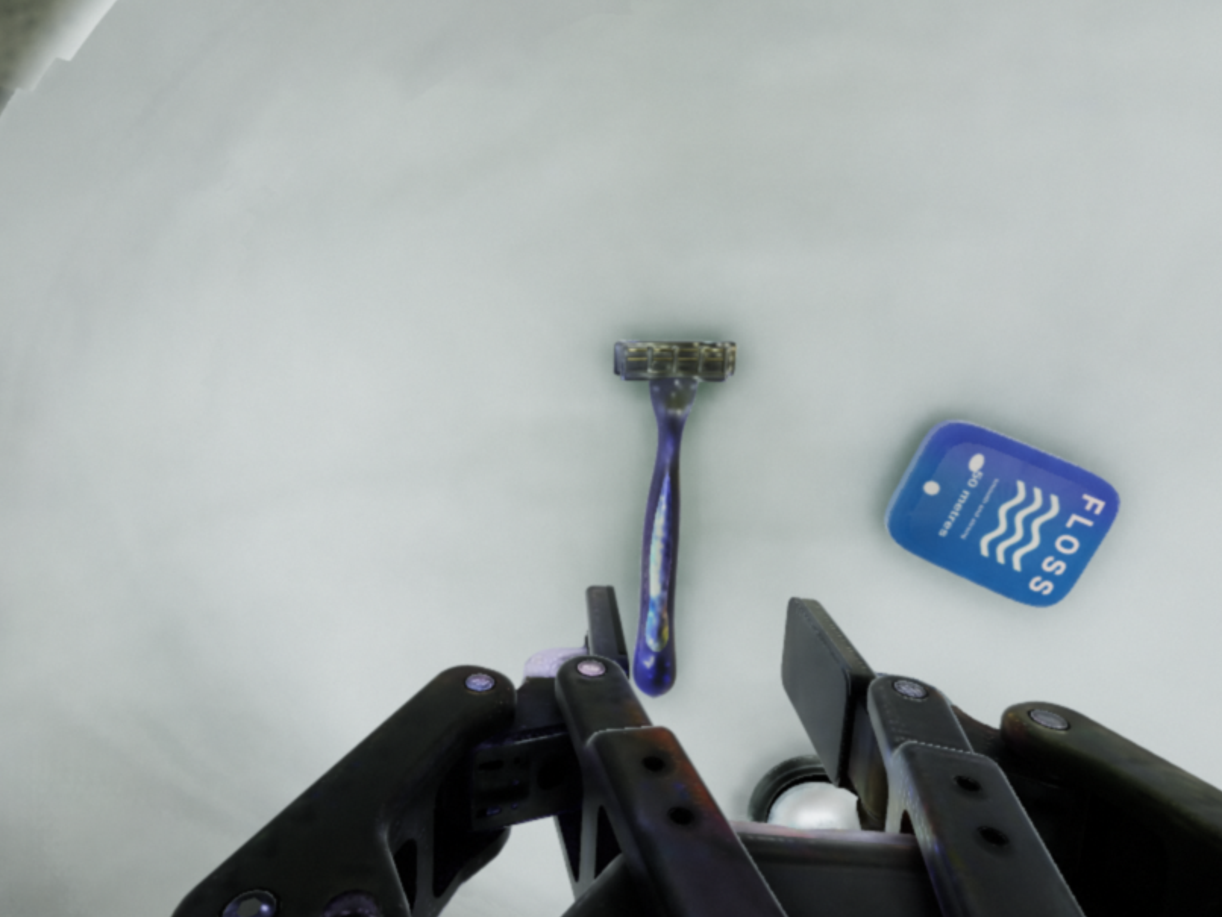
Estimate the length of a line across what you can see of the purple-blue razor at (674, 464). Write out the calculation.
Actual size ≈ 11.9 cm
Edge pixels: (674, 341), (674, 685)
Size in the image = 685 − 341 = 344 px
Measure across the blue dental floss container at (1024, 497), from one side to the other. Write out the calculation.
Actual size ≈ 4.4 cm
Edge pixels: (970, 580), (1032, 445)
Size in the image = √((1032 − 970)² + (580 − 445)²) = 149 px
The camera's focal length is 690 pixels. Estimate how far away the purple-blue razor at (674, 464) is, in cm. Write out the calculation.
Depth = focal length × actual size / size in the image = 690 × 11.9 / 344 = 23.9 cm
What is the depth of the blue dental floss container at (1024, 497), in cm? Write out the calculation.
Depth = focal length × actual size / size in the image = 690 × 4.4 / 149 = 20.4 cm
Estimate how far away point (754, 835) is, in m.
0.084
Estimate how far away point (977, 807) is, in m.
0.081
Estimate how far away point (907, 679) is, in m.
0.117
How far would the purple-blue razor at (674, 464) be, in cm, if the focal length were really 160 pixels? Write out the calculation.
Depth = focal length × actual size / size in the image = 160 × 11.9 / 344 = 5.5 cm
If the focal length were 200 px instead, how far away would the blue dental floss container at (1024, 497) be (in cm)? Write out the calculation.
Depth = focal length × actual size / size in the image = 200 × 4.4 / 149 = 5.9 cm
